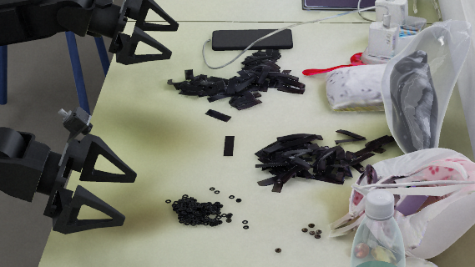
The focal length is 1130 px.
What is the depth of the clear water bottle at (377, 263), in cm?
129.1
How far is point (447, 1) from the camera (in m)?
2.125
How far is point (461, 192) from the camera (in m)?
1.485
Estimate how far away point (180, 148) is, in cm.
178.0
